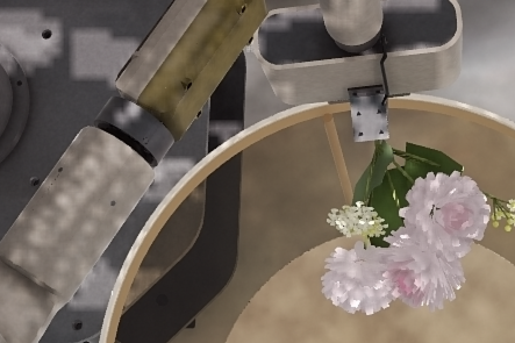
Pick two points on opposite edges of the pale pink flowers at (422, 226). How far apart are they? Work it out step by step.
Actual size ≈ 14.2 cm
Edge pixels: (367, 314), (461, 165)
Size in the image = √((461 - 367)² + (314 - 165)²) = 176 px
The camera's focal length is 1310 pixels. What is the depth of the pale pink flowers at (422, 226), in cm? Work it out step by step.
Distance from the camera = focal length × actual size / size in the image = 1310 × 14.2 / 176 = 105.7 cm
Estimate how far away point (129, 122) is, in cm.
78.0
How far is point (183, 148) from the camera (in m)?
1.533
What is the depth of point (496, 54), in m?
1.894
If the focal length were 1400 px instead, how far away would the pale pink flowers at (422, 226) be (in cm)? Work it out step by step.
Distance from the camera = focal length × actual size / size in the image = 1400 × 14.2 / 176 = 113.0 cm
